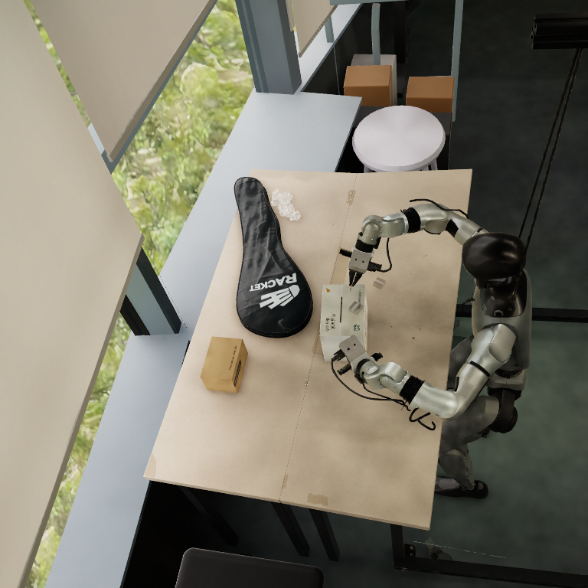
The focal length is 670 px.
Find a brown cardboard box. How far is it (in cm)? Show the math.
Position in the image: (220, 378)
Edge pixels: (217, 391), (231, 337)
Apparent size = √((231 - 217)² + (391 - 337)²) = 56 px
True size ≈ 15.8 cm
Distance = focal length · true size / apparent size = 670 · 15.8 / 56 = 189.0 cm
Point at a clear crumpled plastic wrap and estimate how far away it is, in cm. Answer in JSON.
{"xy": [276, 196], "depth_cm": 230.1}
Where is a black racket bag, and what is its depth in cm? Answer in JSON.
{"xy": [269, 292], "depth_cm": 205.6}
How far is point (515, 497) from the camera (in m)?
2.413
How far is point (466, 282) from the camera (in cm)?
297.1
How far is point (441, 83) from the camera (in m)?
3.230
